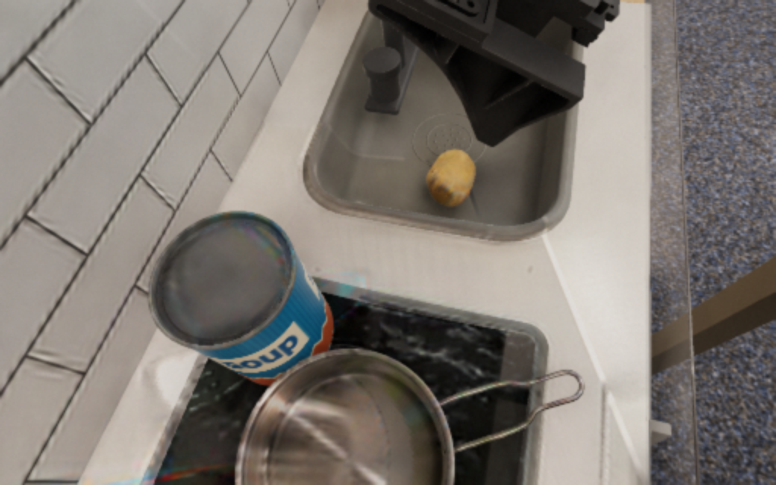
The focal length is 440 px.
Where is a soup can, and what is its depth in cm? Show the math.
Pixel: (217, 309)
Edges: (171, 340), (302, 262)
Apparent span = sqrt((302 - 171)^2 + (340 - 262)^2) = 152 px
True span ≈ 6.0 cm
Distance = focal length * true span / apparent span = 440 * 6.0 / 152 = 17.4 cm
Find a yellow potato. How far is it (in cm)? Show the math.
Pixel: (456, 187)
Edges: (438, 202), (464, 151)
Apparent span = sqrt((464 - 438)^2 + (202 - 151)^2) = 57 px
True span ≈ 4.7 cm
Distance = focal length * true span / apparent span = 440 * 4.7 / 57 = 36.3 cm
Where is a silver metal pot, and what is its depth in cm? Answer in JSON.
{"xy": [366, 434], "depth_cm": 22.6}
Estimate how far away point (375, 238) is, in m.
0.29
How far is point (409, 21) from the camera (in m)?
0.18
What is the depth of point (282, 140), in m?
0.34
